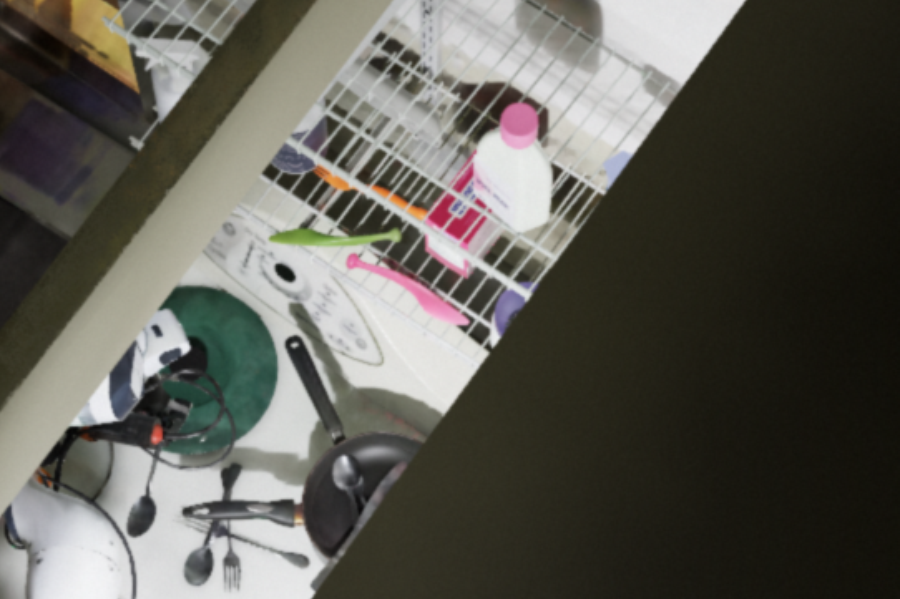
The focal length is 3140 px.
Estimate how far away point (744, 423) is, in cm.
237.7
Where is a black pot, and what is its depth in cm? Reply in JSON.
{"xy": [317, 397], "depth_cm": 419.7}
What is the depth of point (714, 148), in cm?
244.6
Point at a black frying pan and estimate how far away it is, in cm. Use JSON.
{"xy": [327, 525], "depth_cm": 416.0}
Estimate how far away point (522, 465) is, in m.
2.371
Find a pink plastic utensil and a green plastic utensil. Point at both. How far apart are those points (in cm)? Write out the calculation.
Pink plastic utensil: at (435, 302), depth ~ 403.6 cm
Green plastic utensil: at (309, 238), depth ~ 406.7 cm
Gap in the image plane ~ 18.4 cm
Depth gap = 406.7 - 403.6 = 3.1 cm
Distance = sqrt(gap in the image plane**2 + depth gap**2) = sqrt(18.4**2 + 3.1**2) = 18.7 cm
